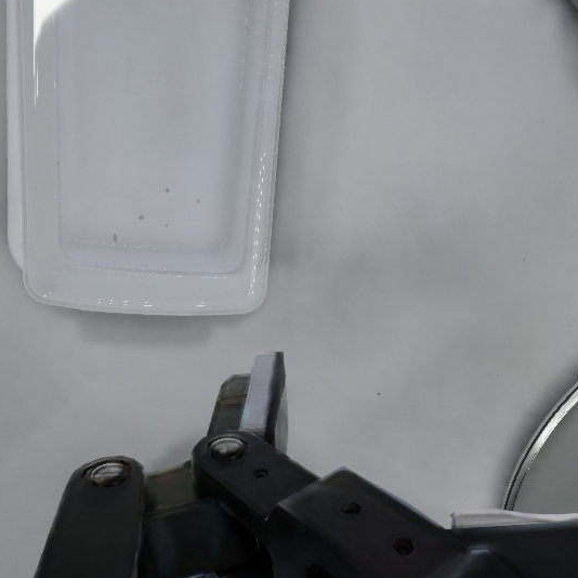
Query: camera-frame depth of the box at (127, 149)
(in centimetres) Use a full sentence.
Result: The box at (127, 149) has a depth from the camera of 19.7cm.
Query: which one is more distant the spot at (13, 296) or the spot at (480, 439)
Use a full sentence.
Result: Between the spot at (13, 296) and the spot at (480, 439), the object deeper in the scene is the spot at (480, 439).
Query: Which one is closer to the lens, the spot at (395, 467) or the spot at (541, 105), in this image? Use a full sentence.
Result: When the spot at (395, 467) and the spot at (541, 105) are compared by distance to the camera, the closer is the spot at (541, 105).
